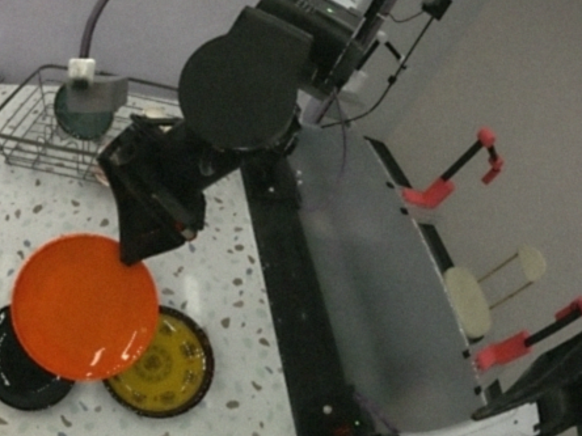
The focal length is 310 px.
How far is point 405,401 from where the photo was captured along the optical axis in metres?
0.494

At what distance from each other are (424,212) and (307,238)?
1.769 ft

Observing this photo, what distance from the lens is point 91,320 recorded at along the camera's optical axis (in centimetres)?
24.5

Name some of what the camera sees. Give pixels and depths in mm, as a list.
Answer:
- red orange plate [57, 317]: 219 mm
- chair [469, 309]: 1384 mm
- wire dish rack [54, 66]: 448 mm

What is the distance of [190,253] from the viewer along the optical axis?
0.489m

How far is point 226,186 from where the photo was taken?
624 mm

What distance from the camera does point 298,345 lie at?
1.560ft

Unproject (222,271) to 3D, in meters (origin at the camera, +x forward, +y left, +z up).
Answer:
(0.498, 0.114, -0.090)

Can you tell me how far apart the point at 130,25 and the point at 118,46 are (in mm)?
67

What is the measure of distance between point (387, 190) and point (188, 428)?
2.729 ft

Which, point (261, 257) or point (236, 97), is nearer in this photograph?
point (236, 97)

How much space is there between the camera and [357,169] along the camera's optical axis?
91.8cm

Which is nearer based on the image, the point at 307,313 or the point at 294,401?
the point at 294,401

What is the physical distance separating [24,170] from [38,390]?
0.396 metres

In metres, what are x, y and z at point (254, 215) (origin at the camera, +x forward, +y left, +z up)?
(0.607, 0.072, 0.005)

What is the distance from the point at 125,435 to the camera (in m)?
0.274

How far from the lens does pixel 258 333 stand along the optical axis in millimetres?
460

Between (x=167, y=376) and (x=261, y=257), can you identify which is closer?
(x=167, y=376)
